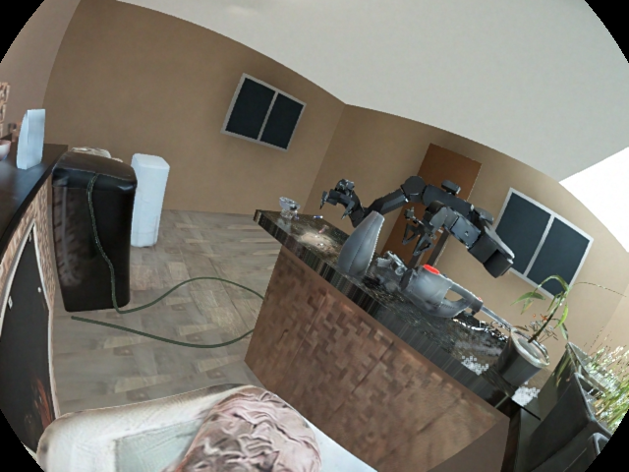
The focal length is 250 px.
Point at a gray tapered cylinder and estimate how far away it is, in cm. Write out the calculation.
Pixel: (360, 256)
Opposite edges: (348, 273), (374, 211)
Size in pixels = √((374 - 348)² + (273 - 211)²) = 67 px
Actual size ≈ 20.2 cm
Distance from the camera = focal length × actual size / size in pixels = 250 × 20.2 / 67 = 75.4 cm
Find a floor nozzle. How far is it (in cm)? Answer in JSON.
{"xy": [402, 266], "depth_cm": 80.1}
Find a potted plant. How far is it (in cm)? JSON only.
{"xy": [514, 355], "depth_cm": 41.7}
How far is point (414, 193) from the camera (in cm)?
121.7
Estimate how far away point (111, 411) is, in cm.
22.9
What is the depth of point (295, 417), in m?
0.35
